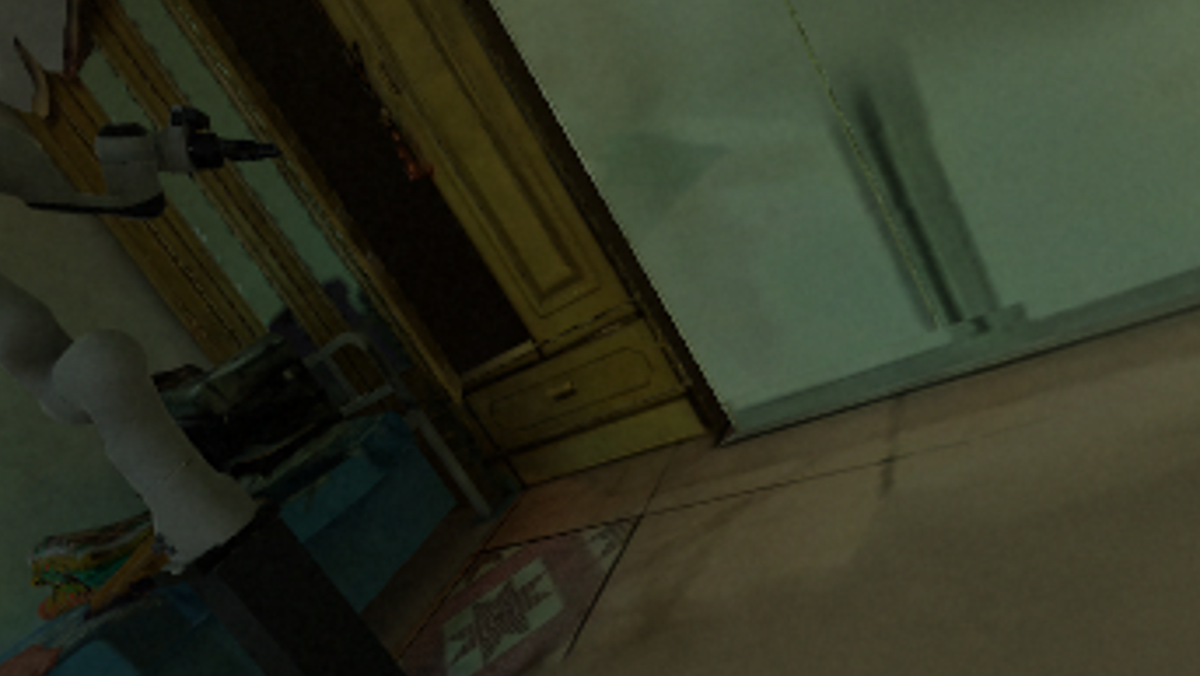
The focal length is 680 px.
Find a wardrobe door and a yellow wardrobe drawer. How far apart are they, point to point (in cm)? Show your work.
Wardrobe door: at (400, 43), depth ≈ 140.7 cm
Yellow wardrobe drawer: at (558, 383), depth ≈ 168.4 cm
Offset in the image plane ≈ 76.8 cm
Depth offset = 168.4 - 140.7 = 27.7 cm
Total distance = sqrt(offset in the image plane^2 + depth offset^2) = sqrt(76.8^2 + 27.7^2) = 81.6 cm
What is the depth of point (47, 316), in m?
1.056
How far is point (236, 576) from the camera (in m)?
1.117
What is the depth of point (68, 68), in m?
1.890
